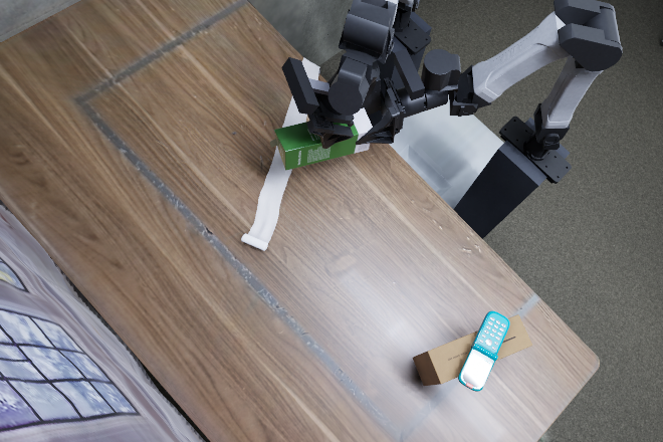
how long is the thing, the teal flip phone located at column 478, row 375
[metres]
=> 0.155 metres, roughly.
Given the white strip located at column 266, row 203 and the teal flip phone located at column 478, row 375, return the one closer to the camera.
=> The teal flip phone is nearer.
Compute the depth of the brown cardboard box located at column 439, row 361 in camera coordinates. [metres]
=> 0.849 metres, roughly.
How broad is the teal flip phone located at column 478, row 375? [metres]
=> Approximately 0.054 metres.
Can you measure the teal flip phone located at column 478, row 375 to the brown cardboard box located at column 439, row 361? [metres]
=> Around 0.075 metres.
